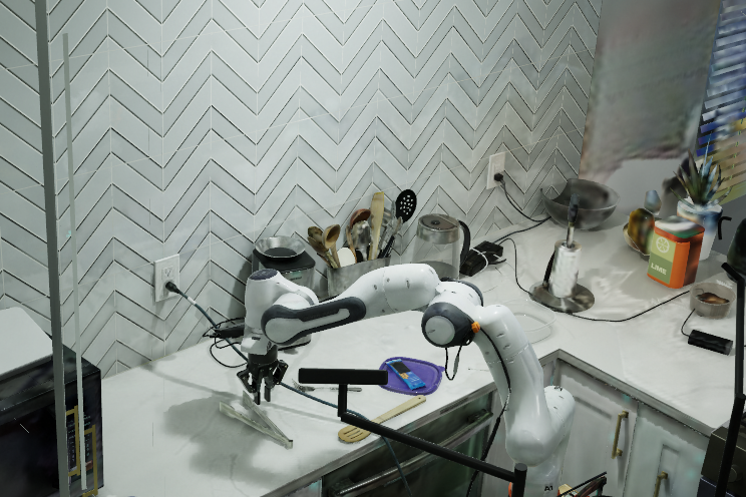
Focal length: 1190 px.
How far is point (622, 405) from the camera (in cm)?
330.6
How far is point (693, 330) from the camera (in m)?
3.484
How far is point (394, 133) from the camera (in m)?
3.581
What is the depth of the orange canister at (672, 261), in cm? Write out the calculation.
Real span ≈ 23.5 cm
Endpoints: (668, 287), (681, 216)
Span in pixels = √((681 − 668)² + (287 − 216)²) = 72 px
Depth = focal length × real span / span in pixels = 1190 × 23.5 / 72 = 388.4 cm
